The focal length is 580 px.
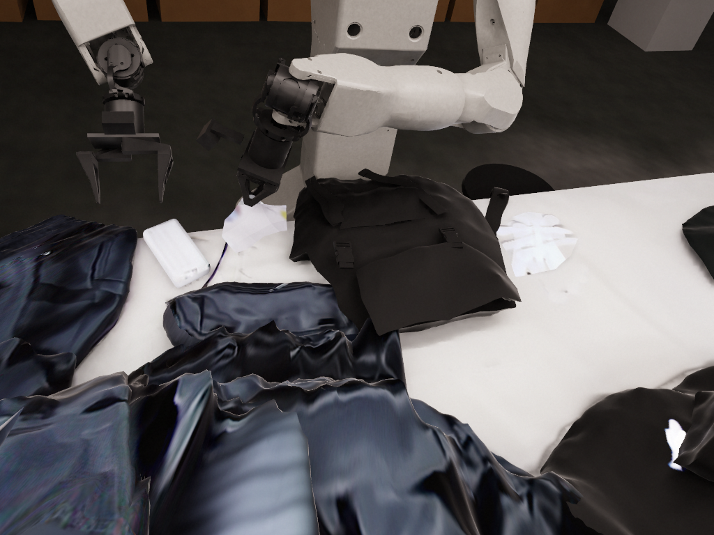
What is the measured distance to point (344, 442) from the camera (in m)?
0.659

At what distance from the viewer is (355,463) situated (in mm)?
646

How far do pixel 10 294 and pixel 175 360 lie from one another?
0.292 meters

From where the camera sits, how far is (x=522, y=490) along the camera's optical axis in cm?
74.0

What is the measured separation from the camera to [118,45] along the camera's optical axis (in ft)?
2.920

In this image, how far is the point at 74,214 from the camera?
219.2 cm

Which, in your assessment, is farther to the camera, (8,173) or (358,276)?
(8,173)

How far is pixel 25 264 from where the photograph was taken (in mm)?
985

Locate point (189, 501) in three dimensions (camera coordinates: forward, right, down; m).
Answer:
(0.515, -0.148, 0.207)

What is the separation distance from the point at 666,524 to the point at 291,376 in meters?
0.540

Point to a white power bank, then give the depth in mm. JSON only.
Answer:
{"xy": [176, 252], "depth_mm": 1070}

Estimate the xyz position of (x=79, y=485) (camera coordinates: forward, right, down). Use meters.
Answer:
(0.466, -0.221, 0.174)

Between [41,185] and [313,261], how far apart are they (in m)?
1.694

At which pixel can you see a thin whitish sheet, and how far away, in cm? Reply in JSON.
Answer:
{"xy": [241, 219], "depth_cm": 99.4}

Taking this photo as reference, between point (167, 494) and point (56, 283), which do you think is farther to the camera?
point (56, 283)

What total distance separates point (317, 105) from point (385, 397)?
1.537 ft

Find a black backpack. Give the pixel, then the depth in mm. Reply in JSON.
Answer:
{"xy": [384, 242], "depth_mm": 1102}

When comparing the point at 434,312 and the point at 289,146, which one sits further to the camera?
the point at 434,312

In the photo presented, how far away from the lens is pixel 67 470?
0.490 m

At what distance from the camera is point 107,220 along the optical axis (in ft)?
7.197
